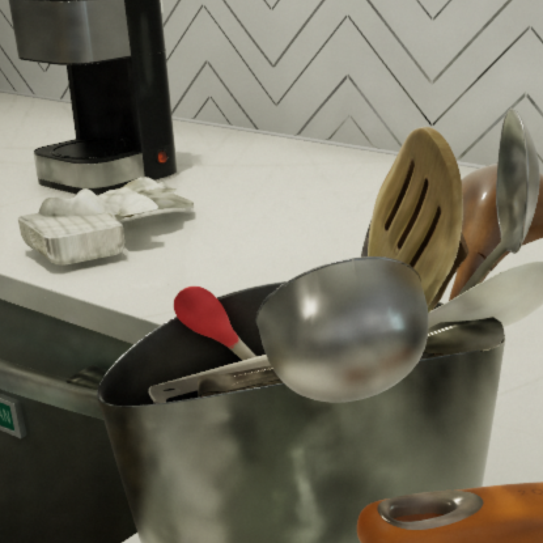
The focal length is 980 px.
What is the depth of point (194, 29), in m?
1.627
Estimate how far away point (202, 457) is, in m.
0.458
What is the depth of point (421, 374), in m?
0.464
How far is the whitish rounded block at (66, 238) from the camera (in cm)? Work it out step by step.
Real span: about 11.4 cm
Endpoints: (23, 240), (124, 236)
Span in pixels = sqrt((124 - 23)^2 + (240 - 236)^2) = 101 px
Distance = focal length * real span / span in pixels = 980 * 11.4 / 101 = 110.6 cm
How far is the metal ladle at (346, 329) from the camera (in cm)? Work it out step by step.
Real span: about 6.4 cm
Endpoints: (265, 354), (427, 306)
Span in pixels = sqrt((427 - 265)^2 + (354 - 306)^2) = 169 px
Distance = focal length * real span / span in pixels = 980 * 6.4 / 169 = 37.1 cm
